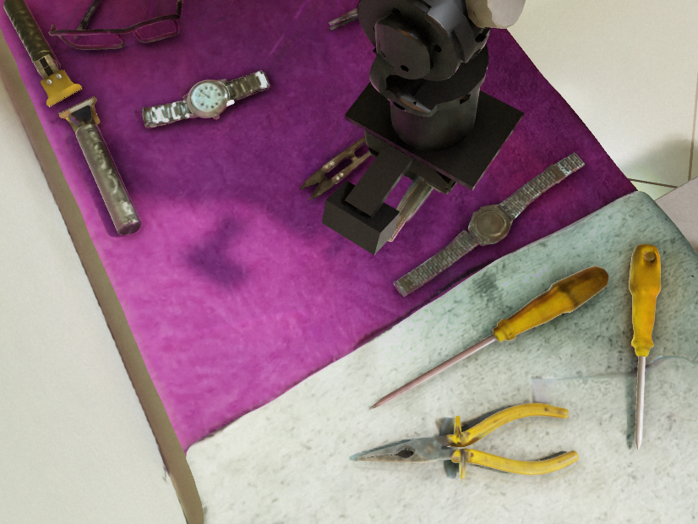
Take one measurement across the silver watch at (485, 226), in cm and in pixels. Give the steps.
Actual size ≈ 20.0 cm
Endpoints: (395, 287), (582, 162)
Size in pixels = sqrt((582 - 395)^2 + (287 - 162)^2) = 225 px
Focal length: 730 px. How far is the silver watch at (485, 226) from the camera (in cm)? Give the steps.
Depth = focal length * actual size / size in pixels = 730 * 20.0 / 225 = 64.9 cm
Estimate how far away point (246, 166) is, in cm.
68.0
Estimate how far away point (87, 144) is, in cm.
67.8
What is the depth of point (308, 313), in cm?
61.9
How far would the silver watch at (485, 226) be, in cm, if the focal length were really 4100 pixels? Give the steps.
Depth = focal length * actual size / size in pixels = 4100 * 20.0 / 225 = 364.4 cm
